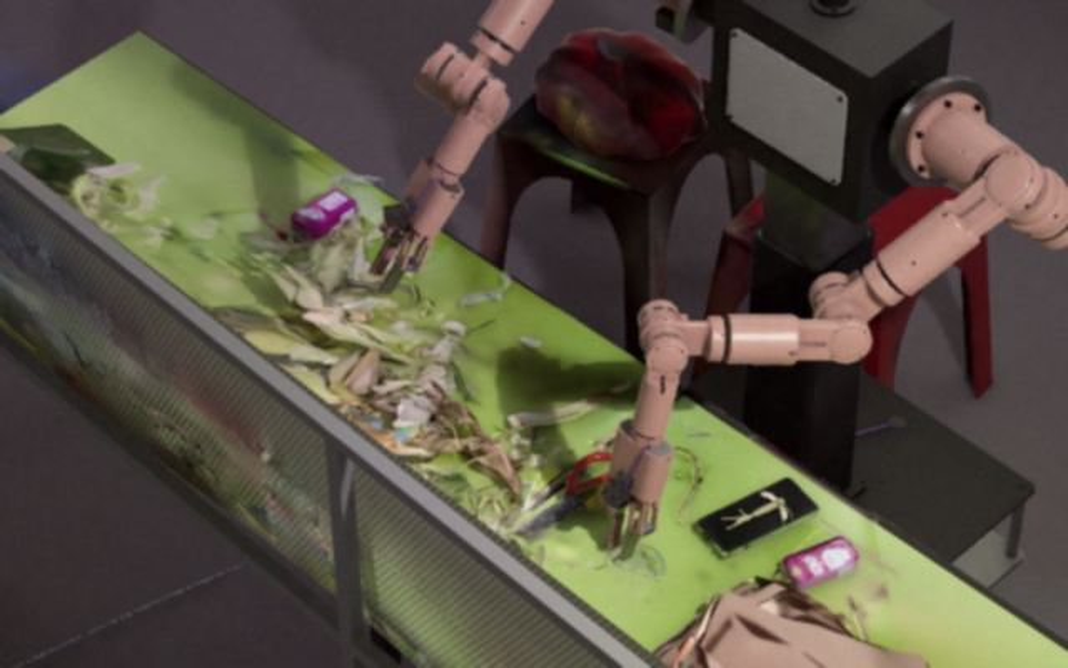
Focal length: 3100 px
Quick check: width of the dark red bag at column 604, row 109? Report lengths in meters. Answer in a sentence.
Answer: It's about 0.28 m across.
